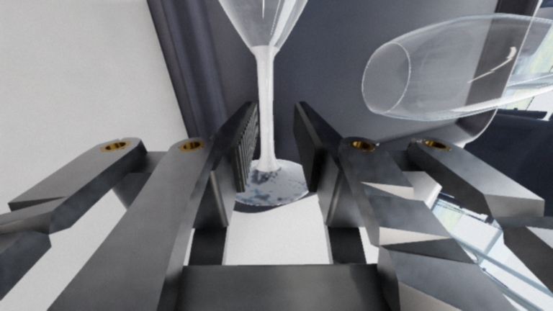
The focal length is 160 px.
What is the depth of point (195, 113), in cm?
9.9
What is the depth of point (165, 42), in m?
0.083
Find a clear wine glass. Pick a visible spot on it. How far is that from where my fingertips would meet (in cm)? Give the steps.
Where the fingertips would meet: pixel (275, 117), depth ~ 10.9 cm
Clear wine glass: pixel (423, 90), depth ~ 11.9 cm
Forward = object depth - fingertip depth = 11.9 - 10.9 = 1.0 cm
Right of the fingertips ~ 11.0 cm
Down from the fingertips ~ -2.3 cm
Total distance = sqrt(forward**2 + right**2 + down**2) = sqrt(1.0**2 + 11.0**2 + (-2.3)**2) = 11.3 cm
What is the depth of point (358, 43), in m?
0.151
